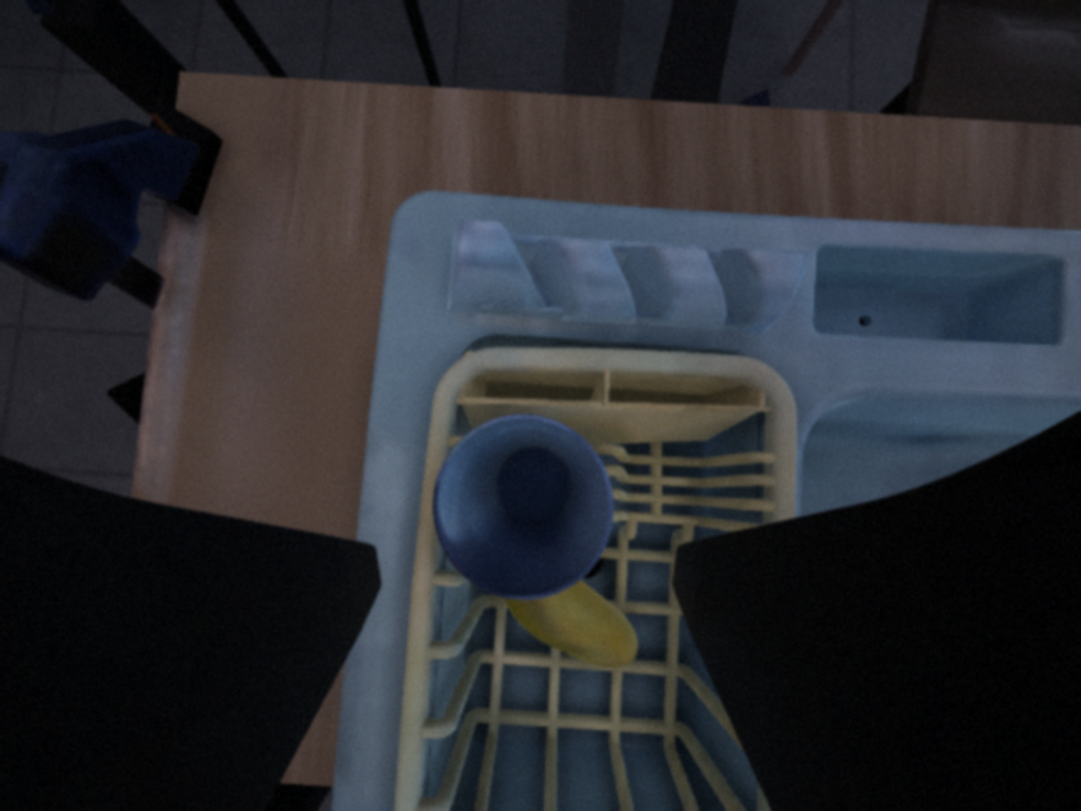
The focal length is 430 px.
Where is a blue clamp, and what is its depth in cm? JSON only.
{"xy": [100, 178], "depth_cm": 19.8}
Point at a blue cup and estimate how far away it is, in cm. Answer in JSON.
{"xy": [512, 526], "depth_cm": 17.2}
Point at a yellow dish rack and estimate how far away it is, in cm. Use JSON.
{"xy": [502, 384], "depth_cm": 19.6}
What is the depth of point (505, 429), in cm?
13.5
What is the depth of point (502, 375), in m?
0.184
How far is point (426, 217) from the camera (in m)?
0.168
